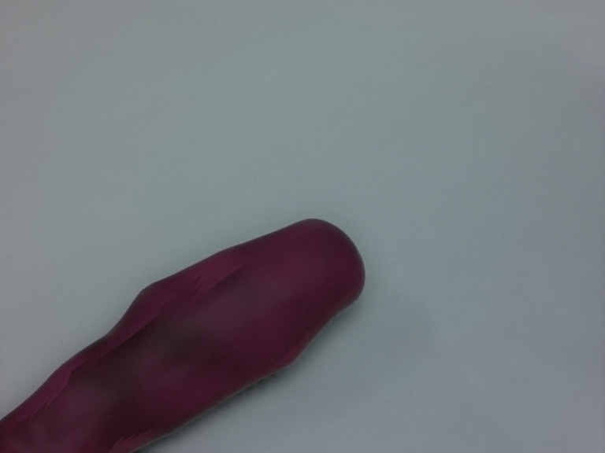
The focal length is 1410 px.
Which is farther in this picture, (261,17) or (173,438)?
(261,17)

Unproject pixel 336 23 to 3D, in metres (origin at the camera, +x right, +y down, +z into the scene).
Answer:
(0.011, -0.065, 0.453)

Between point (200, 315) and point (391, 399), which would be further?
point (391, 399)

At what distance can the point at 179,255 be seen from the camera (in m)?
0.395

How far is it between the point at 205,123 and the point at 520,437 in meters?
0.135

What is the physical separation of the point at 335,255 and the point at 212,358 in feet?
0.136

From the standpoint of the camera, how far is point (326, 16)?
45.4cm

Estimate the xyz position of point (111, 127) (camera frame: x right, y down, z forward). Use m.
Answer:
(-0.057, -0.030, 0.422)

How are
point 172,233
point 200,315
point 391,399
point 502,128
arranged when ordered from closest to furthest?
point 200,315 < point 391,399 < point 172,233 < point 502,128

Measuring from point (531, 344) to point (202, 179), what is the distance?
106 mm

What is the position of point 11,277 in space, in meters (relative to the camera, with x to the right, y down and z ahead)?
(-0.080, 0.014, 0.388)

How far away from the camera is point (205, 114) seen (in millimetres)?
427

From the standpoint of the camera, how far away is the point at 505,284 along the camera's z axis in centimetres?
39.5

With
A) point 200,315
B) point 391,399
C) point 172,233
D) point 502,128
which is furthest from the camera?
point 502,128

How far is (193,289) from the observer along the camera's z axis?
1.155 feet

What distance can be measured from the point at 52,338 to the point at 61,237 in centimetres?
3.4

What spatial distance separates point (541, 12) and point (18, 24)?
16.9 centimetres

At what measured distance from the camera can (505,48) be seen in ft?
1.476

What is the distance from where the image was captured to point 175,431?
1.188 feet

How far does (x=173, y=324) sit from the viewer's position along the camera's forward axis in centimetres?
34.6

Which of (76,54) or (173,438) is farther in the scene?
(76,54)

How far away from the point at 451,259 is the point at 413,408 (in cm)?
5.0

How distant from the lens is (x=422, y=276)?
0.395m
